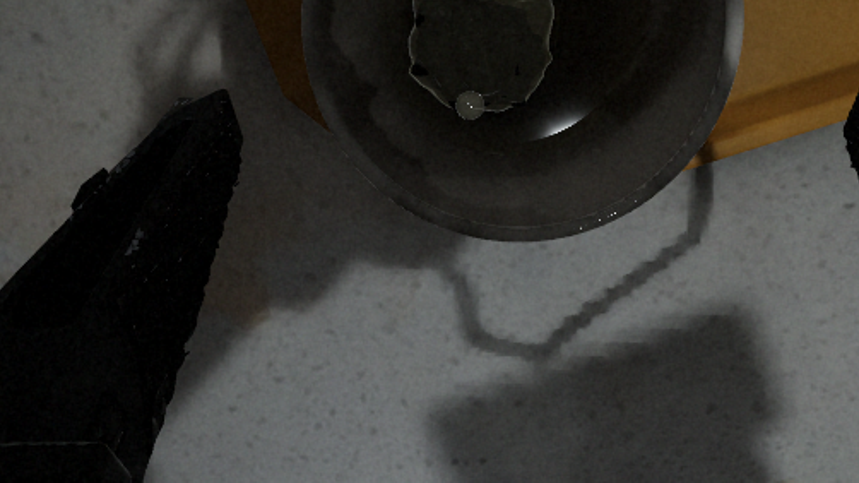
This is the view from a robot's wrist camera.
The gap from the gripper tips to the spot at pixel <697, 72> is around 53 mm.
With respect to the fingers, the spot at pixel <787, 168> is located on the right.
